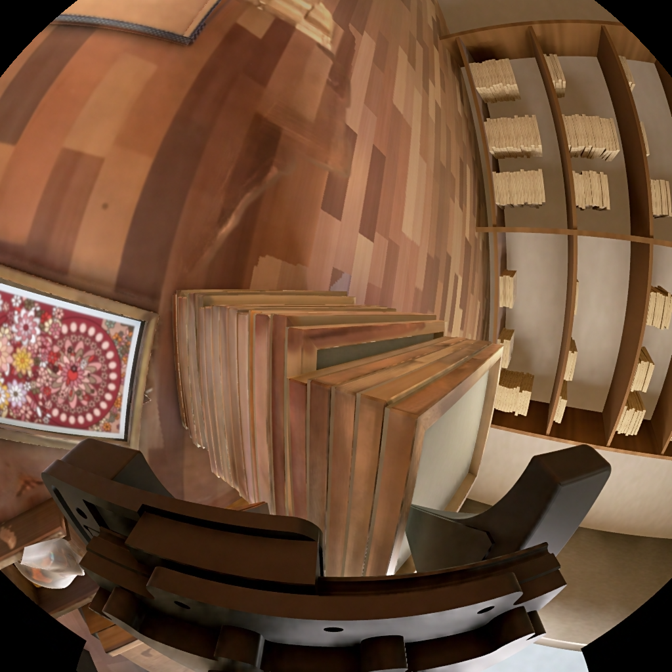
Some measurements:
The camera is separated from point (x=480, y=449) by 27.6 centimetres.
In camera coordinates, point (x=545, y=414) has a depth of 145.2 centimetres.
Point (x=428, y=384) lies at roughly 13.4 centimetres from the camera.
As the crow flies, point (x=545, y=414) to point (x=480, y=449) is 168.1 centimetres.
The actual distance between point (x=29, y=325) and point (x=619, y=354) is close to 216.8 centimetres.
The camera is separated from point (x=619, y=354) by 112.8 centimetres.
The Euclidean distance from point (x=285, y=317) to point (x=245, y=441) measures 10.6 centimetres.
